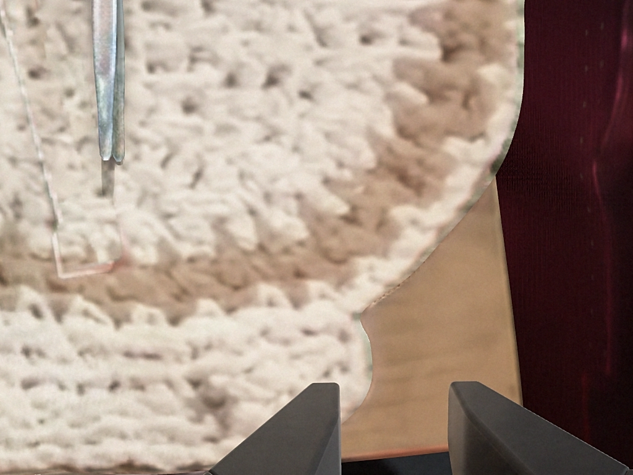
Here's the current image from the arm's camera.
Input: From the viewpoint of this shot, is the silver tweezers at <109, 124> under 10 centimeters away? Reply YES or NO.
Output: NO
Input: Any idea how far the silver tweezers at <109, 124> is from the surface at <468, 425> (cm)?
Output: 14.3 centimeters
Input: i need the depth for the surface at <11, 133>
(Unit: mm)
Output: 214 millimeters
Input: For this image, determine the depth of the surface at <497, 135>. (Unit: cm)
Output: 21.0 centimeters
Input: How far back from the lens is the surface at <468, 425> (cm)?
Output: 9.1 centimeters
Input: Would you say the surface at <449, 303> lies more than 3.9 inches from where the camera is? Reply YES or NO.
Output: YES
